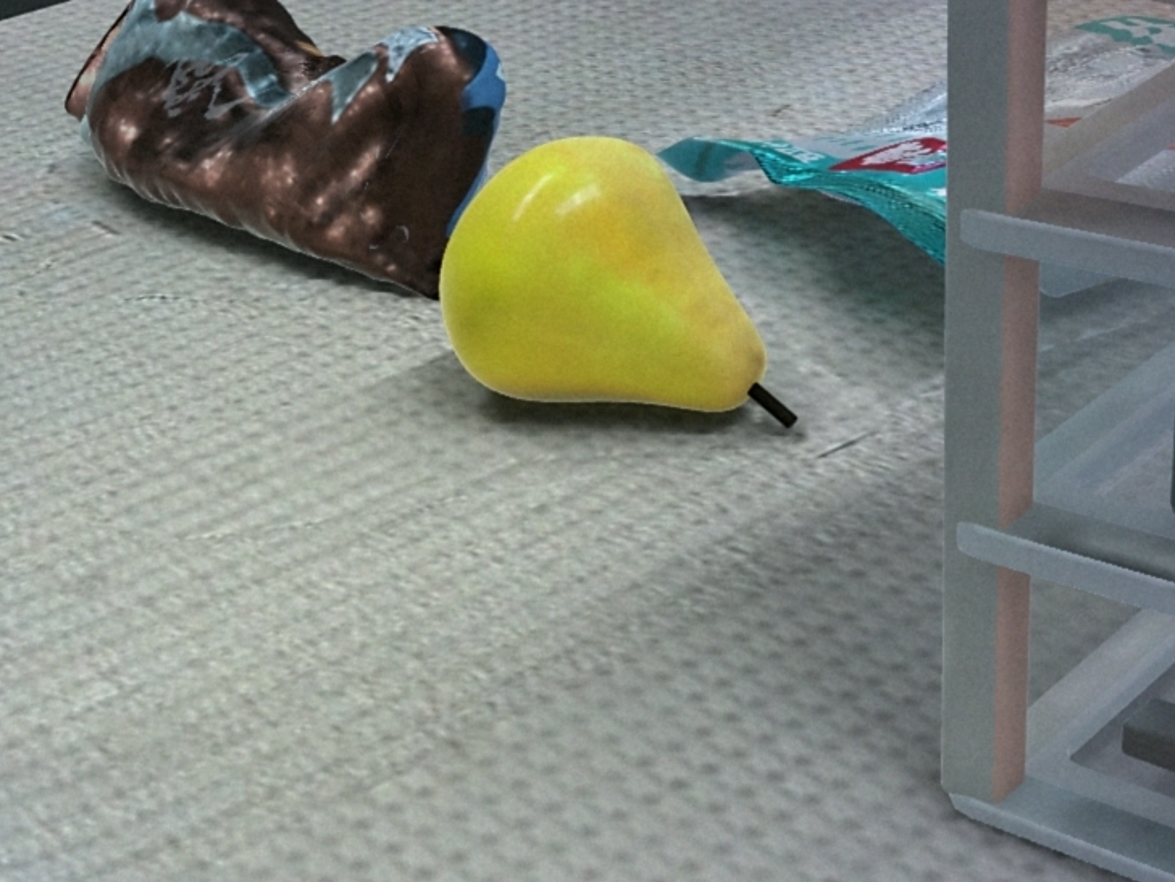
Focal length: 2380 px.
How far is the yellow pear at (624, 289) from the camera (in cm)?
63.2
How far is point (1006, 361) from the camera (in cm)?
42.1
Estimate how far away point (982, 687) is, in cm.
45.7
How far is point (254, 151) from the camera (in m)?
0.768
